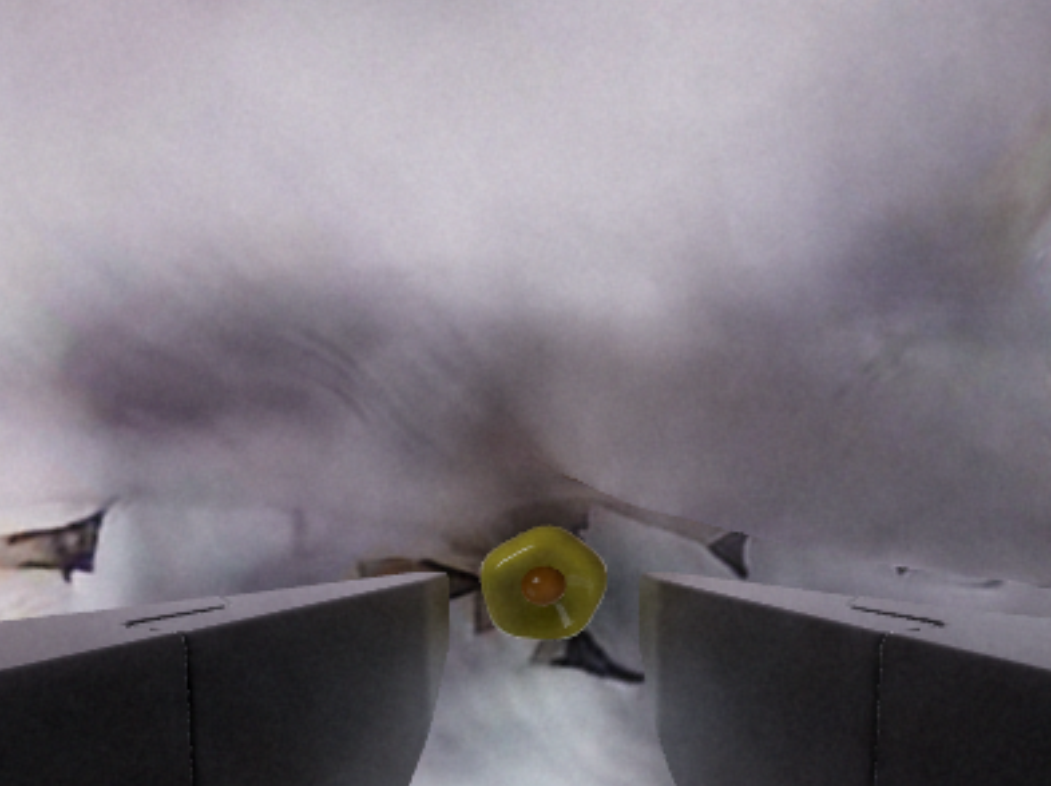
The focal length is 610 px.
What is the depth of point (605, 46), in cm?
7.5
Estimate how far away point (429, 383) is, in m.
0.089
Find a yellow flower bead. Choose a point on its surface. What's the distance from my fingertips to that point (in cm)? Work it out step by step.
Where the fingertips would meet: pixel (544, 604), depth ≈ 8.3 cm
Yellow flower bead: pixel (552, 562), depth ≈ 8.8 cm
Forward = object depth − fingertip depth = 8.8 − 8.3 = 0.5 cm
Right of the fingertips ≈ 0.1 cm
Down from the fingertips ≈ -0.4 cm
Distance = √(forward² + right² + down²) = √(0.5² + 0.1² + (-0.4)²) = 0.6 cm
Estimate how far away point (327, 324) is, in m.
0.087
